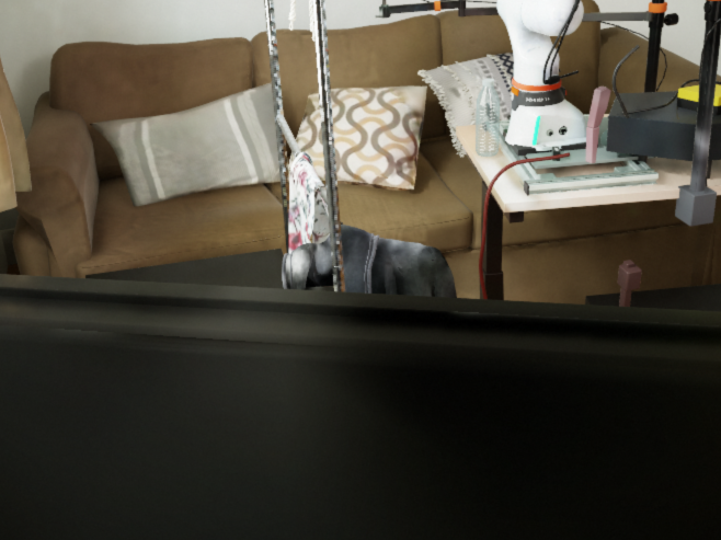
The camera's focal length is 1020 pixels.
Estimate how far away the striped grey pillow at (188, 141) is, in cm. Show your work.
True size ≈ 28.5 cm
Endpoints: (182, 110), (200, 191)
Size in the image = √((200 - 182)² + (191 - 110)²) = 83 px
Depth = focal length × true size / size in the image = 1020 × 28.5 / 83 = 350.2 cm
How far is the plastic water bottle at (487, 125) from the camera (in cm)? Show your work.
True size ≈ 18.1 cm
Endpoints: (487, 86), (487, 156)
Size in the image = 156 - 86 = 70 px
Depth = focal length × true size / size in the image = 1020 × 18.1 / 70 = 263.7 cm
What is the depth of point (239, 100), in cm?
350.5
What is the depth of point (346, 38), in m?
3.608
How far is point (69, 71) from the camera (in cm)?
347.4
